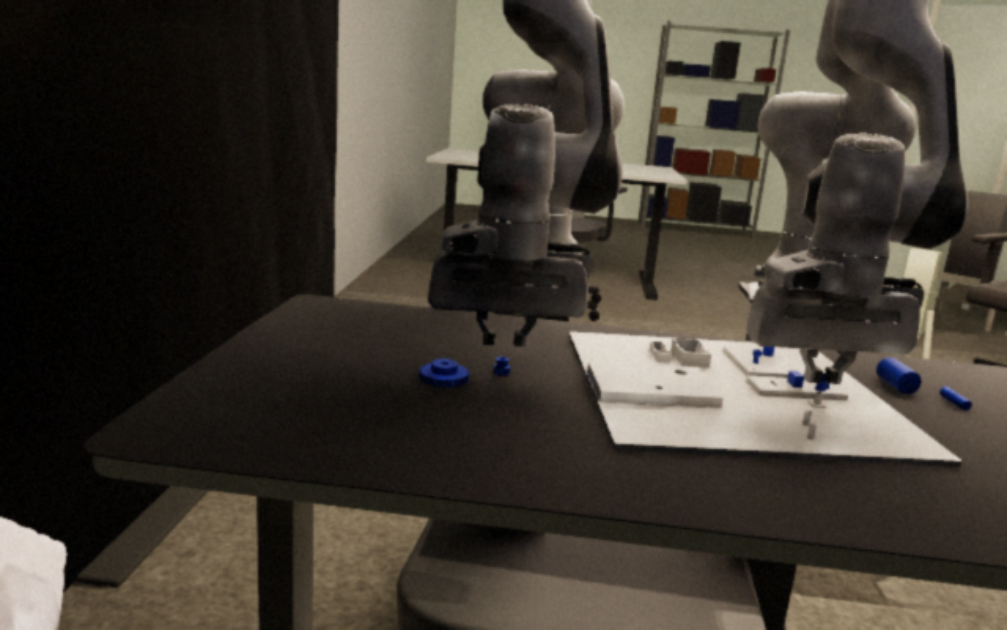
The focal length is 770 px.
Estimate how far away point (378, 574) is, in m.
1.87
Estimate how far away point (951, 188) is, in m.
0.90
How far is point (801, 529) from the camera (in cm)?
68.9
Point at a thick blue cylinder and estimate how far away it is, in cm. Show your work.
Location: (903, 374)
Edge pixels: (878, 362), (918, 388)
Apparent size = √((918 - 878)² + (388 - 362)²) = 48 px
Actual size ≈ 6.3 cm
Distance = focal length · actual size / apparent size = 770 · 6.3 / 48 = 101.1 cm
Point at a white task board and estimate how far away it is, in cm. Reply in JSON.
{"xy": [702, 416], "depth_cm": 90.1}
